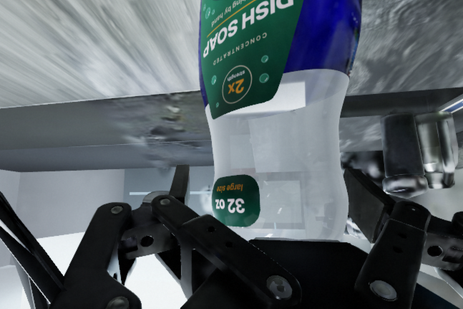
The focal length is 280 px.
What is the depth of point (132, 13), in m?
1.600
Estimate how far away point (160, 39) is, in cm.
184.7
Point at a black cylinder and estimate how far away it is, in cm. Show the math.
Pixel: (396, 131)
Edges: (390, 114), (408, 198)
Apparent size = sqrt((408 - 390)^2 + (198 - 114)^2) = 86 px
Physical size: about 19.5 cm
Depth = focal length * physical size / apparent size = 280 * 19.5 / 86 = 63.5 cm
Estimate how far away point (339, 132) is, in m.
0.822
